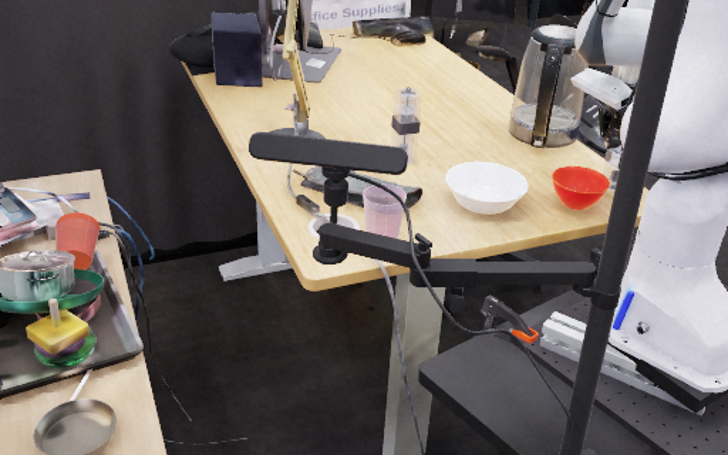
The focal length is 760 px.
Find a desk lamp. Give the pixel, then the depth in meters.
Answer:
(304, 111), 1.649 meters

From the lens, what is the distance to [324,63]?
207.9cm

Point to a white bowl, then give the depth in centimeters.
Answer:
[475, 181], 151.6 centimeters

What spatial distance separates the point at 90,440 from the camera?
1.04m

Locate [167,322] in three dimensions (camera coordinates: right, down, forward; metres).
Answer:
(-0.609, 0.292, 2.355)

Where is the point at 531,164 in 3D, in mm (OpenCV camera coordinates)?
(358, -135, 1631)

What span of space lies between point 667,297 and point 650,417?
0.560ft

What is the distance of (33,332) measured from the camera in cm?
114.2

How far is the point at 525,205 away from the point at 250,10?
1242 mm

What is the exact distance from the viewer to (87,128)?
2.32m

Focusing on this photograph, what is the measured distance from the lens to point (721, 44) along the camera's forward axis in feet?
2.94

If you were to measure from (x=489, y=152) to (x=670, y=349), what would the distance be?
0.69 meters

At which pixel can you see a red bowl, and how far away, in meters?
(593, 184), 1.501 meters

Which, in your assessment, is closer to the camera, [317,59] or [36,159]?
[317,59]

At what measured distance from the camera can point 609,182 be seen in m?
1.46

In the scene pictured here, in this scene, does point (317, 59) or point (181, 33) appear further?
point (181, 33)

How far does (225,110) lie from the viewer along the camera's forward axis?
1.80 meters

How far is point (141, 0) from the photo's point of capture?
7.190 feet

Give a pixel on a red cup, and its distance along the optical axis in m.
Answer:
(74, 239), 1.317 m

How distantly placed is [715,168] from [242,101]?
3.821ft

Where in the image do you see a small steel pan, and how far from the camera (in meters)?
(90, 435), 1.048 meters
